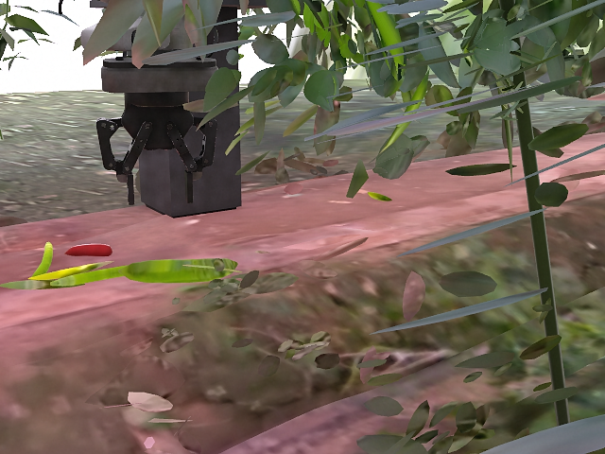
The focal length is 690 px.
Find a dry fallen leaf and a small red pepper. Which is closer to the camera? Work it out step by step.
Dry fallen leaf: at (154, 402), depth ≈ 63.0 cm
Small red pepper: at (95, 249), depth ≈ 92.0 cm
Depths: 63.0 < 92.0
Answer: dry fallen leaf
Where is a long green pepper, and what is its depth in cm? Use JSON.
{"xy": [40, 270], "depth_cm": 83.9}
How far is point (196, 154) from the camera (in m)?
1.123
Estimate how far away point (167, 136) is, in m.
0.825
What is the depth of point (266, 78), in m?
0.506
